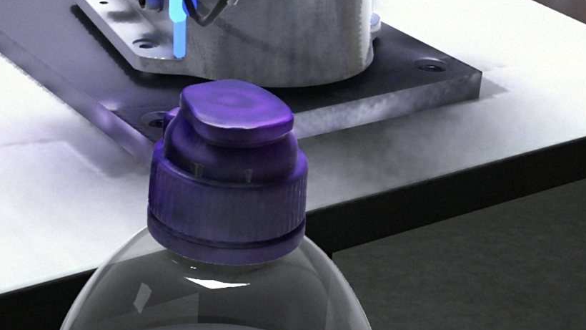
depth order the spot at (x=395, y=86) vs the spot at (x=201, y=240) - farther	spot at (x=395, y=86)
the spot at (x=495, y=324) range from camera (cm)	207.0
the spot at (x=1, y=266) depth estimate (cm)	65.9
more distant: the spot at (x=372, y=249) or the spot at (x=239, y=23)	spot at (x=372, y=249)
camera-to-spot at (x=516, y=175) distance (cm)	83.0
